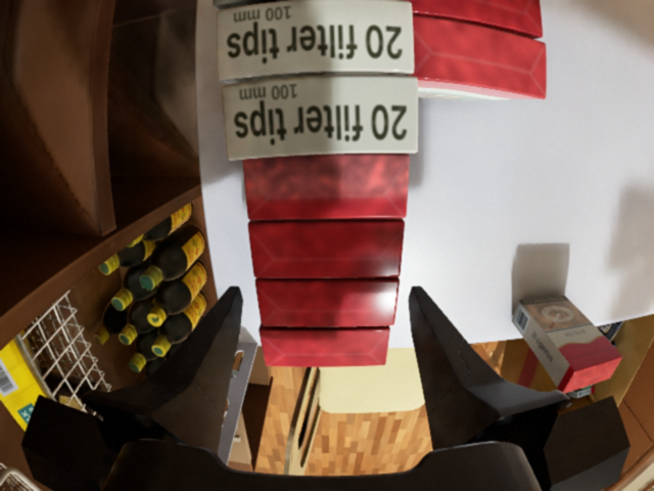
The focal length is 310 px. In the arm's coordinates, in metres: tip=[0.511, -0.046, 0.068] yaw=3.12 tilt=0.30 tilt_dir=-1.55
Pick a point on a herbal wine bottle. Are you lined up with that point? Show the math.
Herbal wine bottle: at (167, 252)
Where the gripper would land: (327, 233)
Offset right in the image ≈ -0.255 m
Offset up in the image ≈ -0.118 m
Image right, in the arm's axes = (cos(yaw), sin(yaw)) = (cos(3.12), sin(3.12)) = (-1.000, 0.022)
Image up, in the arm's axes = (-sin(yaw), cos(yaw)) = (-0.022, -1.000)
Move = offset right × image right + offset up × image up = -0.255 × (-1.000, 0.022) + (-0.118) × (-0.022, -1.000) = (0.258, 0.112) m
Goal = tip + move = (0.511, -0.046) + (0.258, 0.112) = (0.769, 0.066) m
Length of the move = √(0.258² + 0.112²) = 0.281 m
Lined up (within 0.02 m)? 0.281 ≥ 0.02, so no
